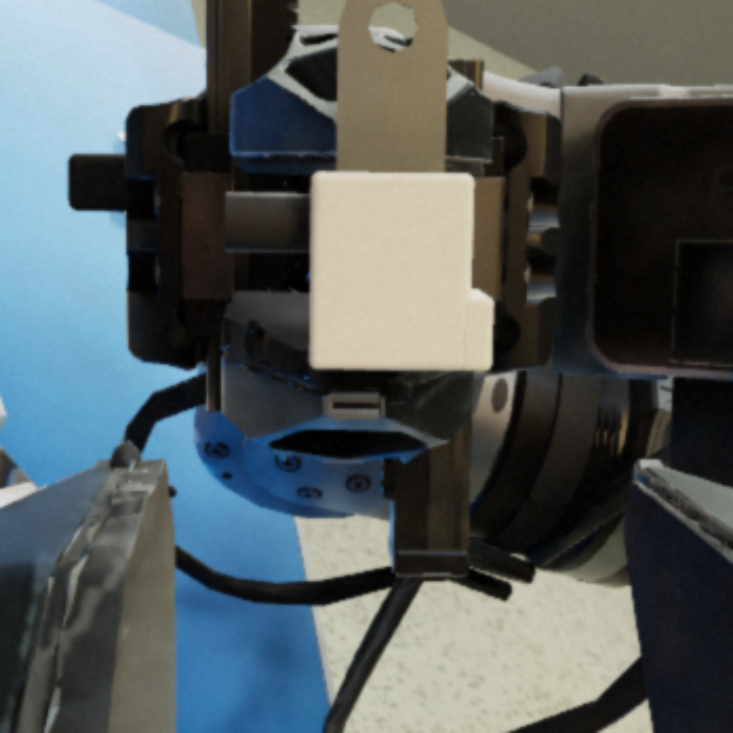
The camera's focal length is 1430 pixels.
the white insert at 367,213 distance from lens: 12.3 centimeters
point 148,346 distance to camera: 20.3 centimeters
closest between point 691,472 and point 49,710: point 49,710
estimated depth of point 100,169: 24.4 centimeters
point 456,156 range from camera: 14.3 centimeters
